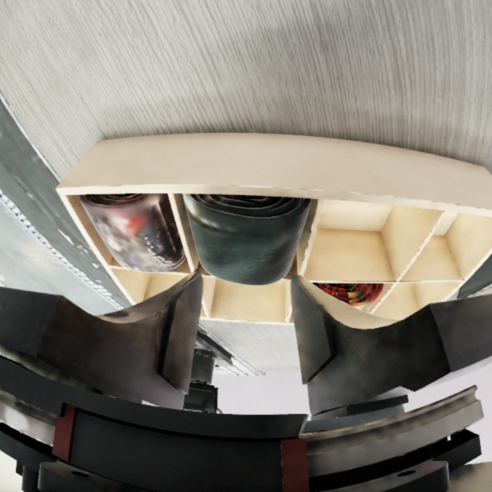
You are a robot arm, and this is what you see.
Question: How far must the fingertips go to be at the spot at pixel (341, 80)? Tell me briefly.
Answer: Close to 4.8 inches.

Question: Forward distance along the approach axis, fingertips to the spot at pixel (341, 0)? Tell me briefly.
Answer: 2.6 inches ahead.

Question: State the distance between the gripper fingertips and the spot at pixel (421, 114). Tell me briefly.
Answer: The fingertips are 5.9 inches from the spot at pixel (421, 114).

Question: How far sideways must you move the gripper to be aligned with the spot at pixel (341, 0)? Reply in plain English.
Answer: Roughly 2.0 inches to the right for the spot at pixel (341, 0).

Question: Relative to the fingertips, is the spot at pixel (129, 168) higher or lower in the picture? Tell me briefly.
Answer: In the picture, the spot at pixel (129, 168) appears higher than the fingertips.

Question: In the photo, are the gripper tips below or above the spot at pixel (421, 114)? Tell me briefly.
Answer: In the photo, the gripper tips are below the spot at pixel (421, 114).

